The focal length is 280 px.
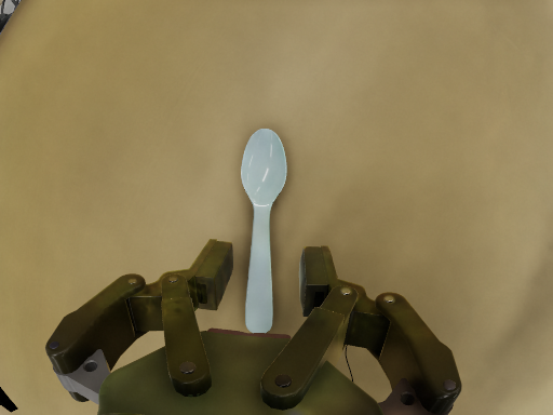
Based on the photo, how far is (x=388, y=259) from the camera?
21.3 centimetres

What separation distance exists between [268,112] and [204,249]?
0.115 m

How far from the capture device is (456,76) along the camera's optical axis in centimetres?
20.3

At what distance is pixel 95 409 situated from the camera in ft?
0.758

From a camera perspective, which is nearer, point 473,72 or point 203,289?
point 203,289

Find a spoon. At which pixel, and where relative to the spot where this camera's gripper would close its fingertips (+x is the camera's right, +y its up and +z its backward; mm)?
(256, 174), offset (-9, 55, -31)

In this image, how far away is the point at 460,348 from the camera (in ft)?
0.703

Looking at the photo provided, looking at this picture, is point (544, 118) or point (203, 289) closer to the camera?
point (203, 289)

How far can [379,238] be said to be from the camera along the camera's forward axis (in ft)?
0.695

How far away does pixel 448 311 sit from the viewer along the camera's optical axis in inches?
8.39

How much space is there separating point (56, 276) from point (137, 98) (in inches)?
7.75

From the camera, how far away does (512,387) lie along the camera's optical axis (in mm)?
215

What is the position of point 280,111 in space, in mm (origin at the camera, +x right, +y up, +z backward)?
(3, 74, -210)

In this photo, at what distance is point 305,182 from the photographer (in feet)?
0.694

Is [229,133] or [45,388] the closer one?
[229,133]

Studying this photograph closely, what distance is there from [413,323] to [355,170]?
14.0cm

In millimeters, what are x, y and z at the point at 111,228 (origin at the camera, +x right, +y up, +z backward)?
(-145, -19, -218)

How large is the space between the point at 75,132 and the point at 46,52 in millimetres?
128
